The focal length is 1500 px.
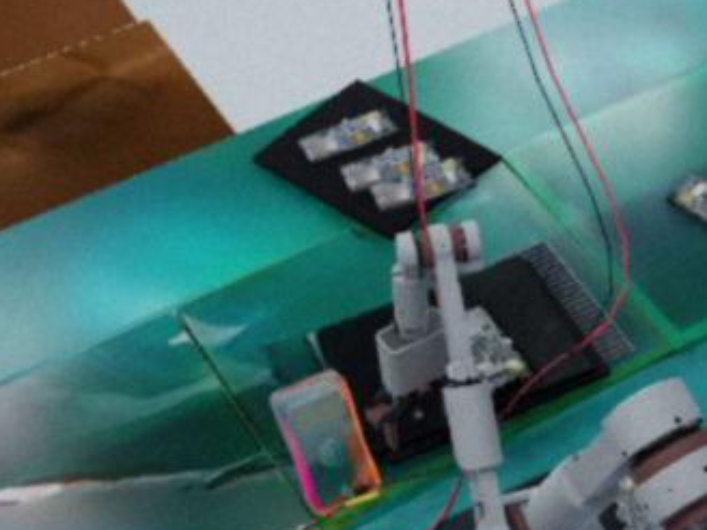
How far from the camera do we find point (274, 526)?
195.6 centimetres

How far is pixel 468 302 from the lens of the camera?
2172 millimetres

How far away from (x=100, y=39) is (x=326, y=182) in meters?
0.80

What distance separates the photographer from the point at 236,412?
209.9 centimetres

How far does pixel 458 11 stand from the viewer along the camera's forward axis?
395.7 centimetres

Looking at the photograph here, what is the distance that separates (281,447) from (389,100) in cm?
73.3

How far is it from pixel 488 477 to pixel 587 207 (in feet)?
2.43

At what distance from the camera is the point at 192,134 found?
276.0cm

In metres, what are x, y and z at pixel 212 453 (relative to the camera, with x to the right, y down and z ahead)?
(-0.193, 0.258, 2.052)

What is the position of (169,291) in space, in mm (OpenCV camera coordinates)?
(-281, 42, 2307)

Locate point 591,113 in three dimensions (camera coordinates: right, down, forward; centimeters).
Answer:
(39.1, -24.9, 247.0)

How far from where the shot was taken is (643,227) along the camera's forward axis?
227.8cm

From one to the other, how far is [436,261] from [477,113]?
2.906ft

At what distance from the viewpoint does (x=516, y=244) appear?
2.28m

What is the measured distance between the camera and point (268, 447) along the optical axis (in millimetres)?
2051

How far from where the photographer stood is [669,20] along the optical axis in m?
2.66
